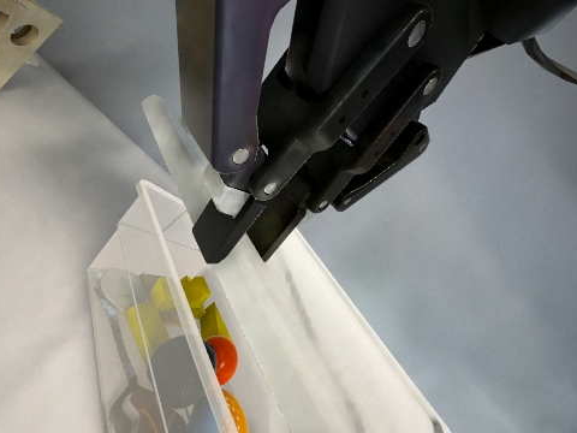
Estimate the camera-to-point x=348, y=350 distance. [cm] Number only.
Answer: 15
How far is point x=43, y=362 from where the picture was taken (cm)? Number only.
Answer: 16
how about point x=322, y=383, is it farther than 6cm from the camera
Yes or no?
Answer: Yes.
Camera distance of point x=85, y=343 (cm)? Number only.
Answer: 19
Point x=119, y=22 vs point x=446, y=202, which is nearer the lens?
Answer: point x=119, y=22
